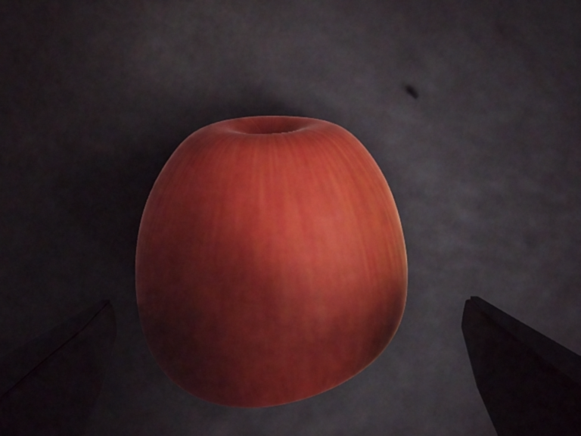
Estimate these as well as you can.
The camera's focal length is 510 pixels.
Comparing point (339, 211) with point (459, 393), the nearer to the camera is point (339, 211).
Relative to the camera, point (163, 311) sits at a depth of 11.4 cm.
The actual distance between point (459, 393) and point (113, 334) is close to 12.7 cm.
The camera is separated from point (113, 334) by 12.6 cm.
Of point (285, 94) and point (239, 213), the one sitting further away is point (285, 94).
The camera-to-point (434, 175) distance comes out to 18.6 cm.
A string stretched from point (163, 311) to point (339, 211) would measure 4.5 cm.
